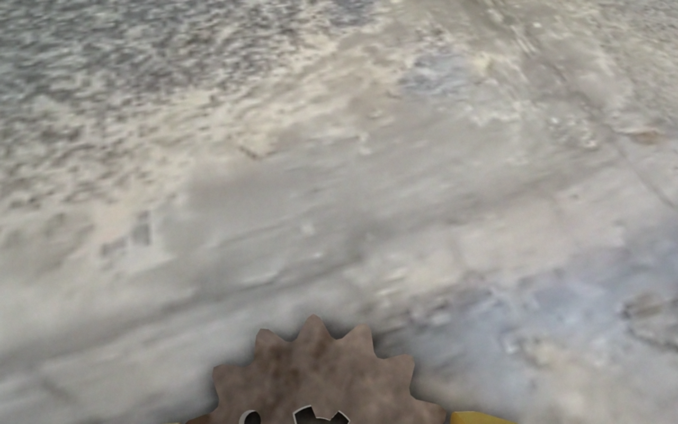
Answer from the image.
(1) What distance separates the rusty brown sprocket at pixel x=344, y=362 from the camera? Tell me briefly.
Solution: The depth is 9.0 centimetres.
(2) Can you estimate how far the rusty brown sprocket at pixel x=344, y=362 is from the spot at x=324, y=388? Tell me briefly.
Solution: roughly 0.7 centimetres
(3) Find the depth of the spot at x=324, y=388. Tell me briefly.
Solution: 8.7 centimetres from the camera.
